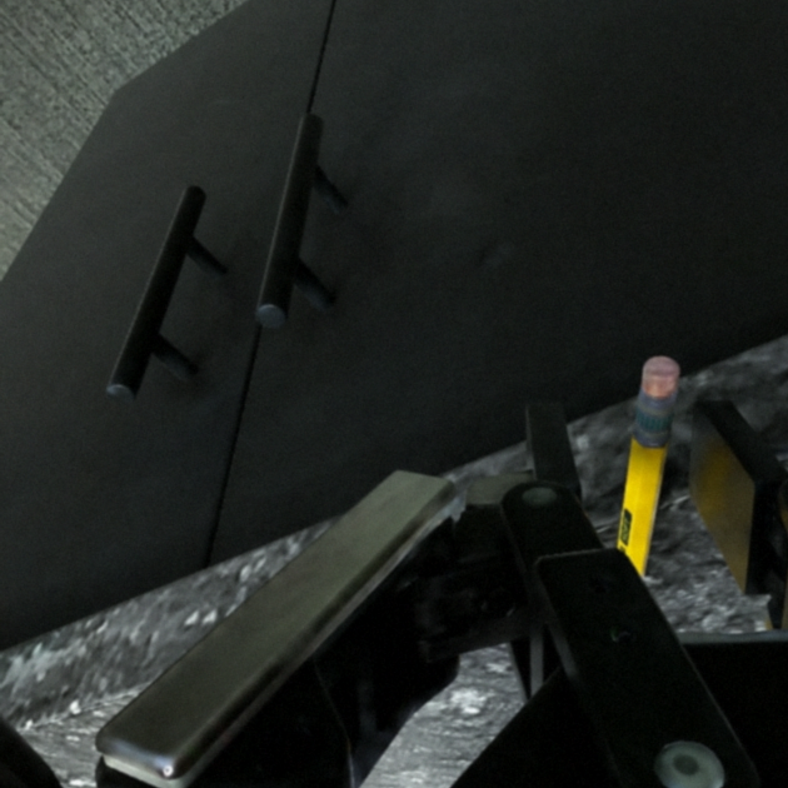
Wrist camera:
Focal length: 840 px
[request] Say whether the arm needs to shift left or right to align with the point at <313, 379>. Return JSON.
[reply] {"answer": "left"}
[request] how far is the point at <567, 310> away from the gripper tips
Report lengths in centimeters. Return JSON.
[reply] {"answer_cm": 11.1}
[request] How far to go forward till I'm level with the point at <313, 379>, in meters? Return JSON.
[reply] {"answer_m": 0.154}
